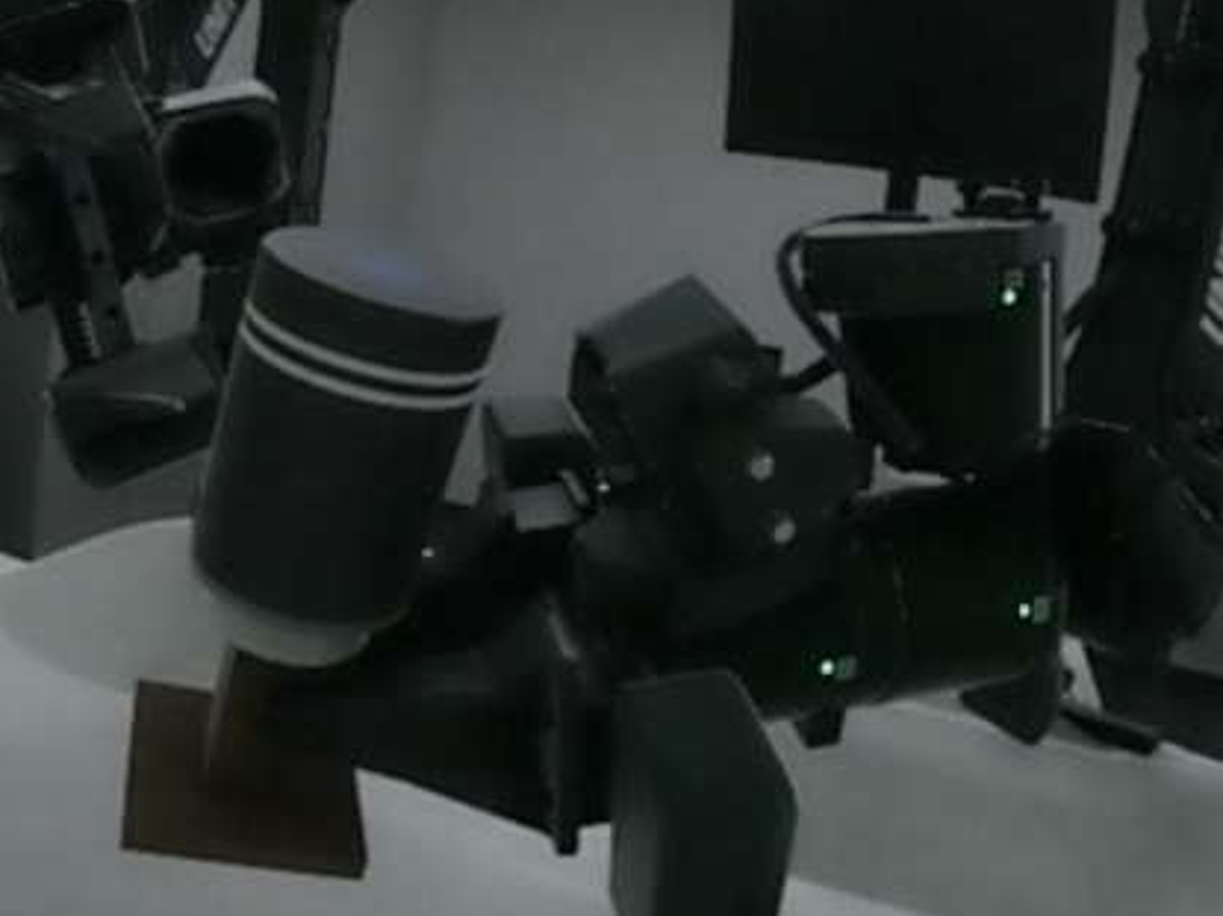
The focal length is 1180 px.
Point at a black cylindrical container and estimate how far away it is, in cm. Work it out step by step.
Location: (352, 537)
Opposite edges: (268, 623), (394, 244)
Apparent span = √((394 - 268)² + (623 - 244)²) = 399 px
Physical span ≈ 8.5 cm
Distance from the camera = focal length × physical span / apparent span = 1180 × 8.5 / 399 = 25.1 cm
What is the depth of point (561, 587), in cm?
30.4
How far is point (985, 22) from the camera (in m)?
0.647
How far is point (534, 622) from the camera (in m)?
0.255
